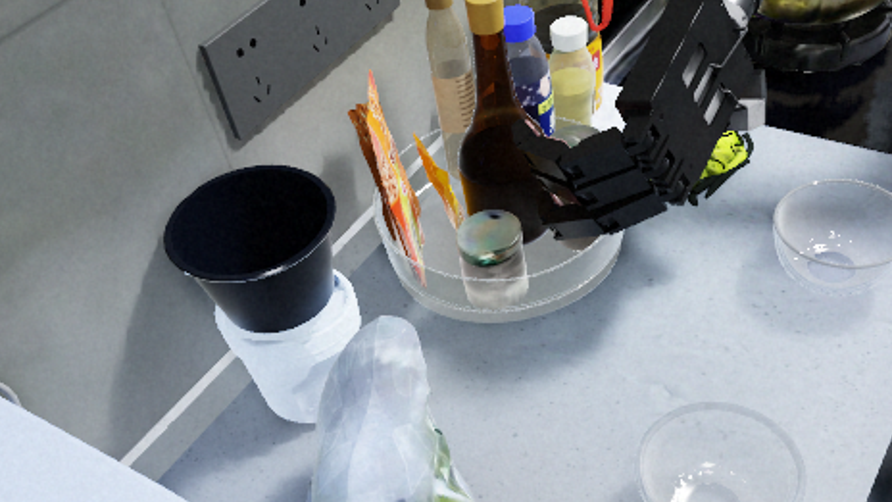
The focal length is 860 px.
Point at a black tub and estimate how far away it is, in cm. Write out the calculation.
Location: (258, 239)
Edge pixels: (207, 180), (328, 301)
Apparent size = sqrt((328 - 207)**2 + (301 - 180)**2) = 171 px
Real size ~ 15.1 cm
Distance = focal length * real size / apparent size = 860 * 15.1 / 171 = 75.9 cm
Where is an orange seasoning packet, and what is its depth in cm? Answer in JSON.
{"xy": [400, 220], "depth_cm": 83.1}
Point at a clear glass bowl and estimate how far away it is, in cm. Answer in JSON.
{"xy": [835, 245], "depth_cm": 90.1}
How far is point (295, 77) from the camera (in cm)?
80.4
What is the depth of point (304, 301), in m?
0.740
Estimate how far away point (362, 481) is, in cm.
58.9
